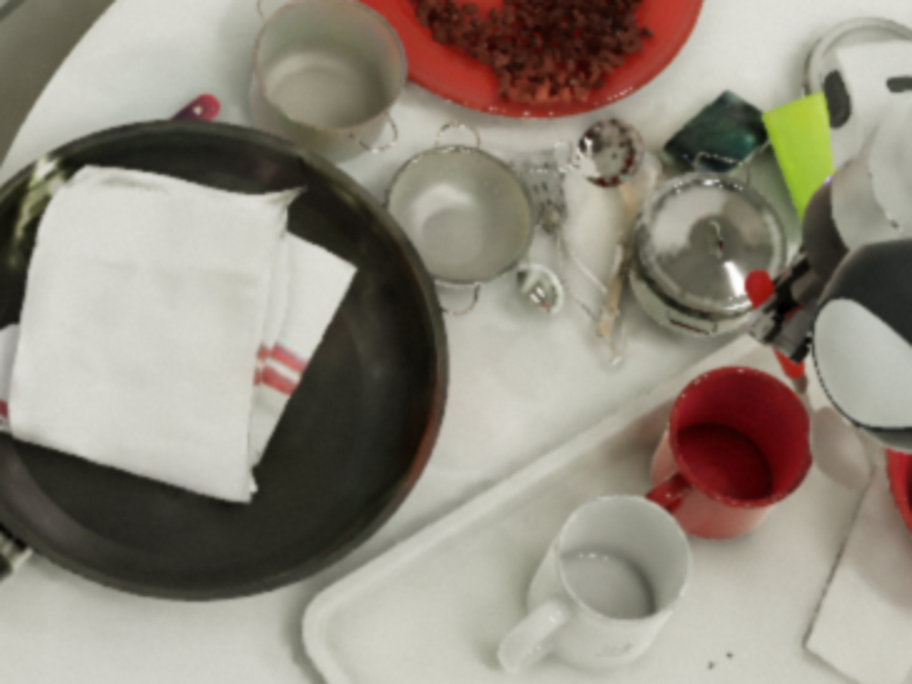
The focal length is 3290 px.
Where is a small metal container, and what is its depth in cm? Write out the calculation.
Location: (456, 185)
Edge pixels: (405, 163), (508, 271)
Size in the image = sqrt((508 - 405)**2 + (271 - 163)**2) = 149 px
Real size ~ 9.6 cm
Distance from the camera = focal length * real size / size in the image = 3290 * 9.6 / 149 = 212.0 cm
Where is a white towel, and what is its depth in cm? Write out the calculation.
Location: (168, 273)
Edge pixels: (102, 464), (222, 190)
Size in the image = sqrt((222 - 102)**2 + (464 - 190)**2) = 299 px
Real size ~ 17.9 cm
Distance from the camera = focal length * real size / size in the image = 3290 * 17.9 / 299 = 197.0 cm
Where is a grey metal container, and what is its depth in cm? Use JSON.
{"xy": [326, 58], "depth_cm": 212.9}
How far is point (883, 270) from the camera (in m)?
1.536
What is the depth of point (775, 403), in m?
2.020
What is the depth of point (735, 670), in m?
2.013
